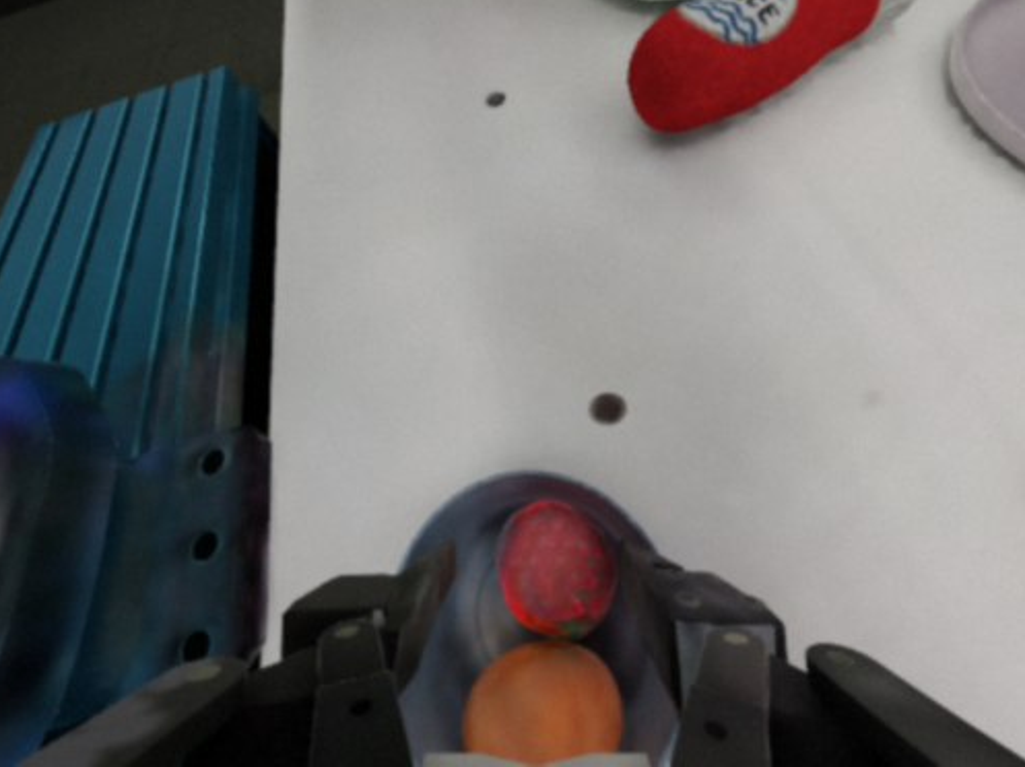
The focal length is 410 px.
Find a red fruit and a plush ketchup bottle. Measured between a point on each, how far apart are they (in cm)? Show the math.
Red fruit: pixel (576, 561), depth ≈ 16.2 cm
Plush ketchup bottle: pixel (712, 31), depth ≈ 24.8 cm
Gap in the image plane ≈ 29.1 cm
Depth gap = 24.8 − 16.2 = 8.6 cm
Straight-line distance = √(gap in the image plane² + depth gap²) = √(29.1² + 8.6²) = 30.3 cm
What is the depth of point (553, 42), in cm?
39.4
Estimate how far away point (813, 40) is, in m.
0.275
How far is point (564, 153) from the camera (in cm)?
32.8
